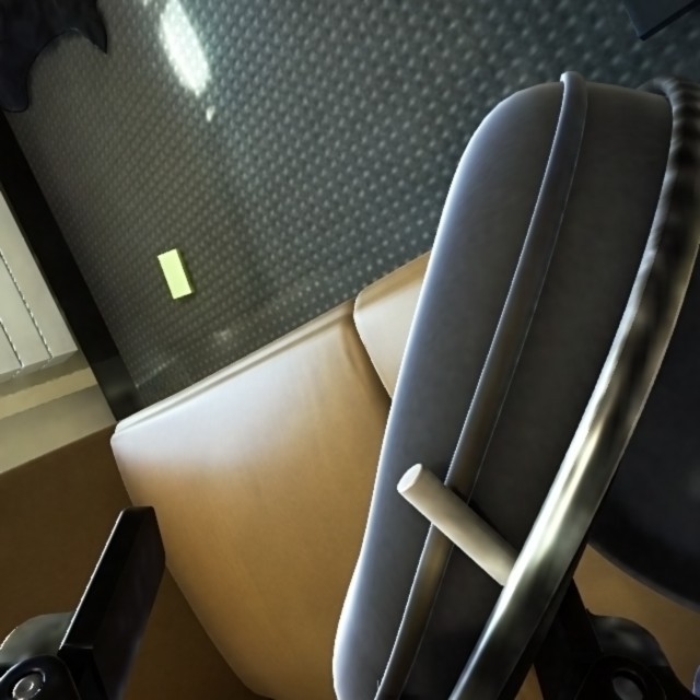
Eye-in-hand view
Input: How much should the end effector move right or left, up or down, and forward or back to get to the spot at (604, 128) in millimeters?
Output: 59 mm right, 91 mm up and 17 mm forward in the hand's frame.
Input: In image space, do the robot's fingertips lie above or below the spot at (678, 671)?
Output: In the image, the robot's fingertips are above the spot at (678, 671).
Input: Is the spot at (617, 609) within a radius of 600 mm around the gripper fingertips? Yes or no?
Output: yes
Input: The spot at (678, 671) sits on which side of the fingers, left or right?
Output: I'd say right.
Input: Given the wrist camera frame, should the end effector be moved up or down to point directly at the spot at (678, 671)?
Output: Nudge it down.
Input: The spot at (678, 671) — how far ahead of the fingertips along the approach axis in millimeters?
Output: Close to 128 mm.
